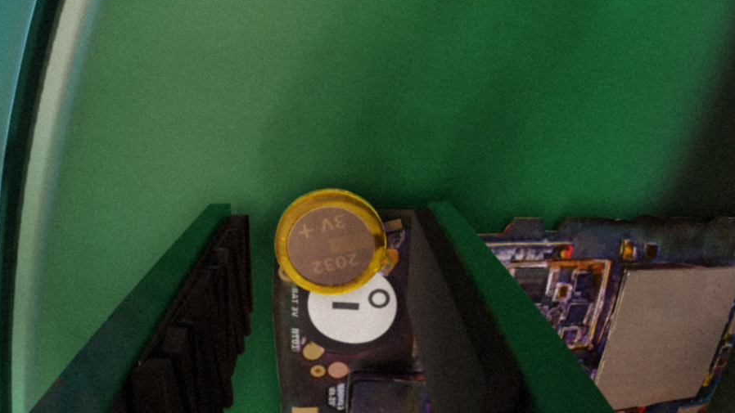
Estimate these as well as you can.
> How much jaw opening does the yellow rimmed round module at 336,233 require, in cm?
2.1 cm
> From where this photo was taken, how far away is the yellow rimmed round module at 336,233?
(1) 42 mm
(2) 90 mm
2
